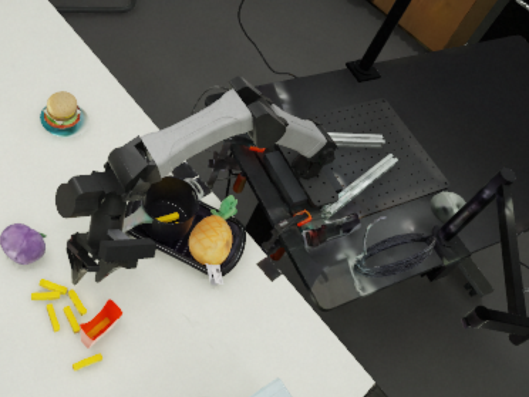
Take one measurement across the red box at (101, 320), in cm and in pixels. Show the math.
Physical size ≈ 8.3 cm
Edge pixels: (81, 339), (118, 306)
Size in pixels = √((118 - 81)² + (339 - 306)²) = 50 px
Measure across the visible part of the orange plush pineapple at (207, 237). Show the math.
Physical size ≈ 8.1 cm
Edge pixels: (190, 235), (231, 241)
Size in pixels = √((231 - 190)² + (241 - 235)²) = 41 px
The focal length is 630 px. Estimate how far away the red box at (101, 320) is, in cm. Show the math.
Depth = focal length · physical size / size in pixels = 630 · 8.3 / 50 = 104.6 cm
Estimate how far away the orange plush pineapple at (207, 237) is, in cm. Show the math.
Depth = focal length · physical size / size in pixels = 630 · 8.1 / 41 = 124.5 cm
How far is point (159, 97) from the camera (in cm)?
262.4
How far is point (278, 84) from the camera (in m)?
1.664
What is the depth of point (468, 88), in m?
1.850
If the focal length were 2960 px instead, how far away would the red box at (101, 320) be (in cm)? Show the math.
Depth = focal length · physical size / size in pixels = 2960 · 8.3 / 50 = 491.4 cm
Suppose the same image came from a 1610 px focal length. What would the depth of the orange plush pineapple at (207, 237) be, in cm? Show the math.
Depth = focal length · physical size / size in pixels = 1610 · 8.1 / 41 = 318.1 cm
